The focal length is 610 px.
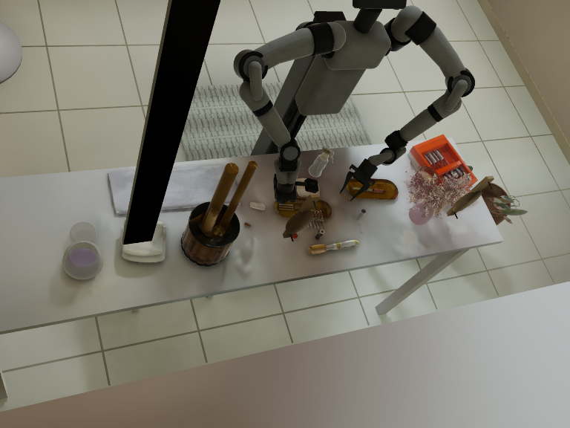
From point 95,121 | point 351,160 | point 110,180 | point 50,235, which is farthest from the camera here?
point 95,121

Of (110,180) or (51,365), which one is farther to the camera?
(51,365)

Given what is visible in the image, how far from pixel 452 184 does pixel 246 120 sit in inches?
60.74

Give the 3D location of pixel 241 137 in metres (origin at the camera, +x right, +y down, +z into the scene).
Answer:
(-0.232, -0.407, 3.280)

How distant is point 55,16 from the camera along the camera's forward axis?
129.73 inches

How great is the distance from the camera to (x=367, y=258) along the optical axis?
6.959 feet

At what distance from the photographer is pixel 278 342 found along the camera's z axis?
280.0 cm

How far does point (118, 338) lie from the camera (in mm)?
2586

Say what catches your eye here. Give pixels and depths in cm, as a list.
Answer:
- long golden-brown rod [245, 181]: 162.9 cm

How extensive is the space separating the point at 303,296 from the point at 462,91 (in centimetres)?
135.1

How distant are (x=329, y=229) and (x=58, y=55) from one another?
1.909m

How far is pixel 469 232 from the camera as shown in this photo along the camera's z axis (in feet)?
7.614

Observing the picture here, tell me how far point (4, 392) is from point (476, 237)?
6.090ft

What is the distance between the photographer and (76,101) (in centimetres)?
308.2

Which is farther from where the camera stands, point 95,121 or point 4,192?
point 95,121

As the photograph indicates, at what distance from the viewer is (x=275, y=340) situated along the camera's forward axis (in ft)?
9.183

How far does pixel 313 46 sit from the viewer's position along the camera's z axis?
5.814 feet

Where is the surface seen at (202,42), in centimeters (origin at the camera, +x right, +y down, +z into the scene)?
(-11.3, -23.3, 83.4)
